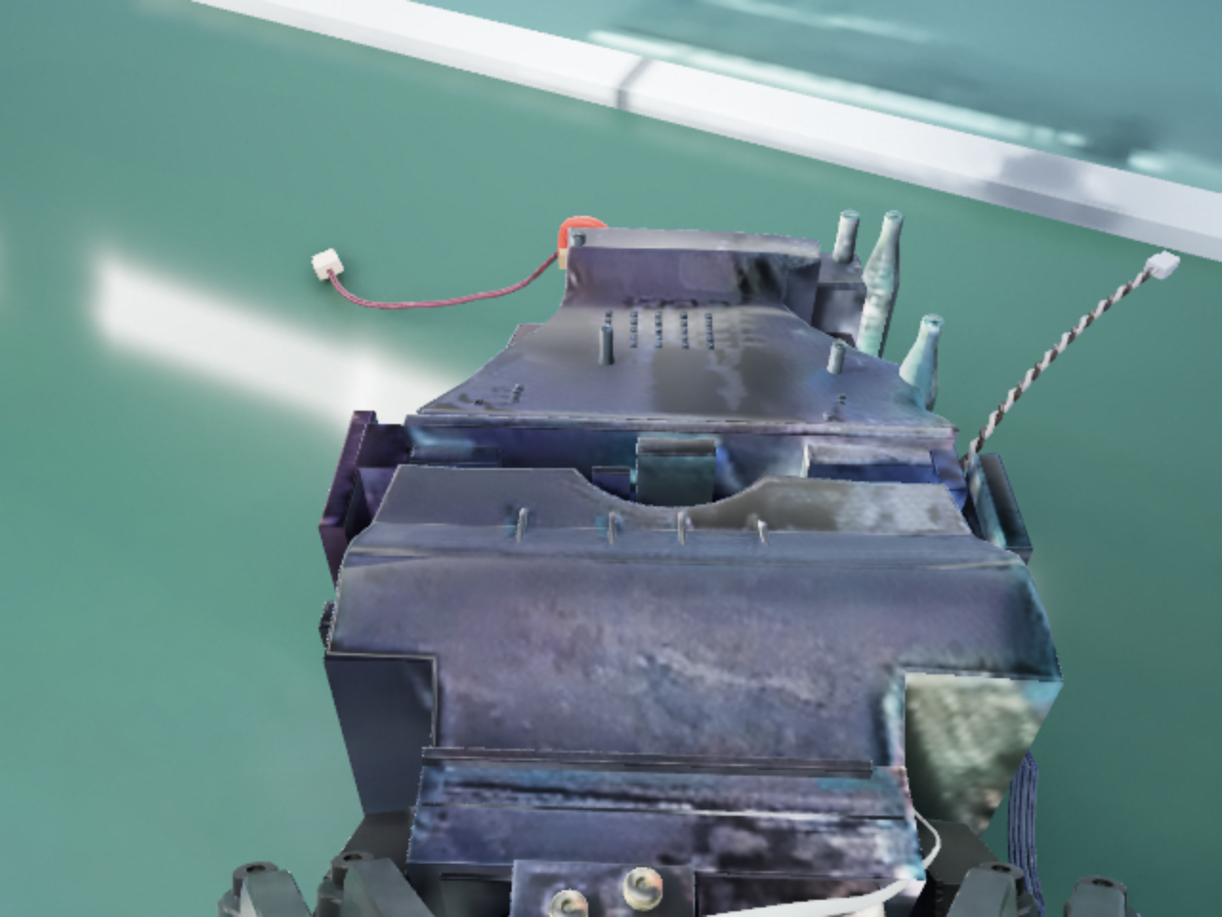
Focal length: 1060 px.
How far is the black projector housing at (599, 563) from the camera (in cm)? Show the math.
True size ≈ 12.7 cm
Edges: (328, 563), (1026, 563)
Size in pixels = 1026 − 328 = 698 px
Depth = focal length × true size / size in pixels = 1060 × 12.7 / 698 = 19.3 cm
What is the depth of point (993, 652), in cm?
18.8
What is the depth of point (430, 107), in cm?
56.5
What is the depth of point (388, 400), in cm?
42.1
